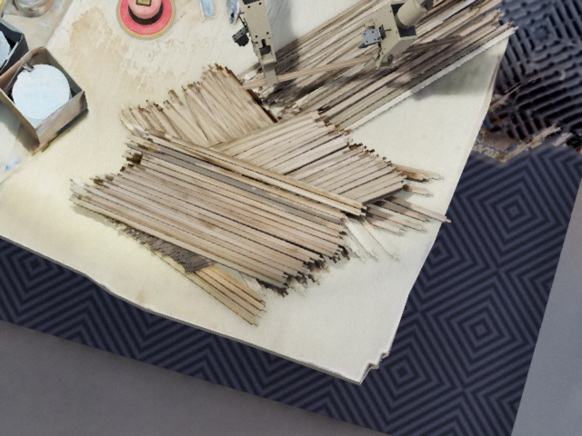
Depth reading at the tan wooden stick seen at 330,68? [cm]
450 cm
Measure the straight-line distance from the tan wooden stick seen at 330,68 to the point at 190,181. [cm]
36 cm
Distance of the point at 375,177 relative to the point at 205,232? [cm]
36 cm
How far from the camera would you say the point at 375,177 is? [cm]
452 cm
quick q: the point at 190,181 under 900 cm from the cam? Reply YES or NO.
YES
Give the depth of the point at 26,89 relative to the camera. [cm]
451 cm
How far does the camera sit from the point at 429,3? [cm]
424 cm
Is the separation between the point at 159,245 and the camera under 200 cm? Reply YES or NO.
NO
